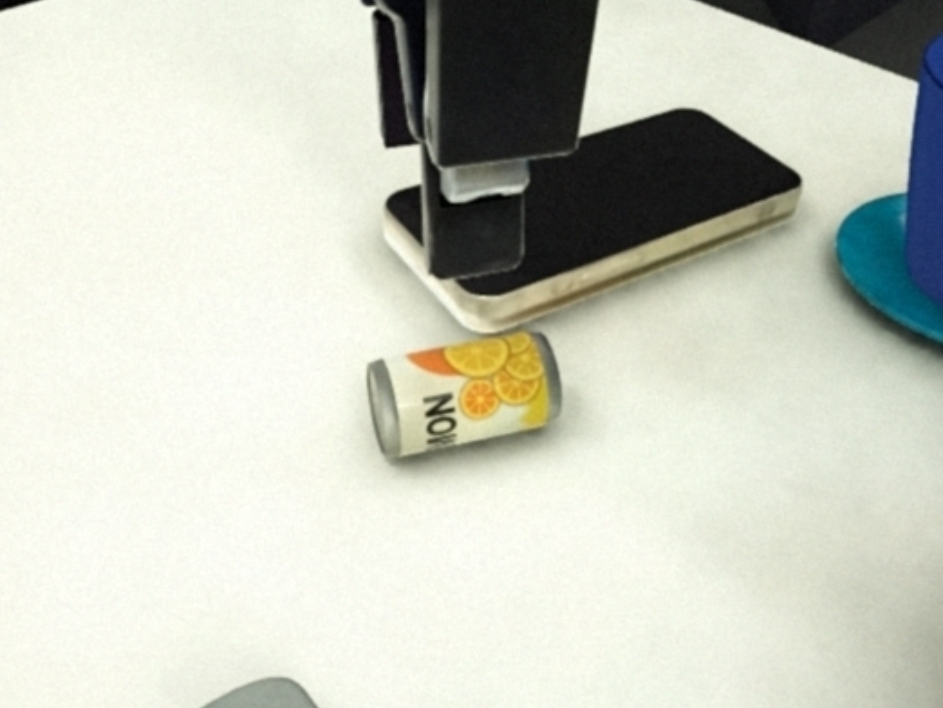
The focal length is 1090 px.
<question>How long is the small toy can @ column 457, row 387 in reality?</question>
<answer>Approximately 5.5 centimetres.</answer>
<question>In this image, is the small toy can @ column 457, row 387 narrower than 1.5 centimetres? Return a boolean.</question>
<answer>False</answer>
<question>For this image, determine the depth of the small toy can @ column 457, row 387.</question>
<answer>The depth is 29.7 centimetres.</answer>
